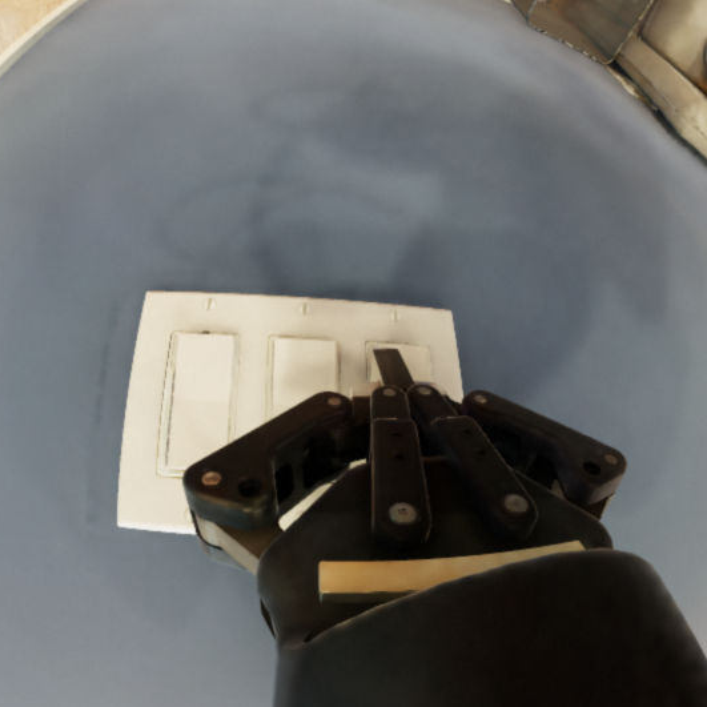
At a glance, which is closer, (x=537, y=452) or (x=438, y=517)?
(x=438, y=517)

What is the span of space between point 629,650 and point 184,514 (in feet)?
0.505

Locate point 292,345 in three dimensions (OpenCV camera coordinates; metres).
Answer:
(-0.027, -0.004, 0.172)

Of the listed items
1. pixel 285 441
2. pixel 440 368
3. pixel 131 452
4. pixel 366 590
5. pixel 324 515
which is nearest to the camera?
pixel 366 590

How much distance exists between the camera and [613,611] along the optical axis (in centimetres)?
3.0

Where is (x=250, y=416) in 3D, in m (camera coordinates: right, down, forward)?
(-0.044, 0.027, 0.161)

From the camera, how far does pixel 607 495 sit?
90 millimetres

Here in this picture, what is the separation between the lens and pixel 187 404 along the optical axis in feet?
0.504

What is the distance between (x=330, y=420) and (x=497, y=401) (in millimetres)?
56

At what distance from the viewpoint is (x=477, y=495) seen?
80mm

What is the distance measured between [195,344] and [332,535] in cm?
11.8

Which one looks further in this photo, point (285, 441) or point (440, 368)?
point (440, 368)

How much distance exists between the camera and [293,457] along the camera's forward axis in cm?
10.3

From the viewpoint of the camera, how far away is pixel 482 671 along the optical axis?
0.028 m

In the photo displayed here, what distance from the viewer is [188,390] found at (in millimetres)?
155

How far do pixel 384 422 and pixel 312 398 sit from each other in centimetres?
2.8

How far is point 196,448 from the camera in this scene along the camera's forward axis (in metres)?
0.148
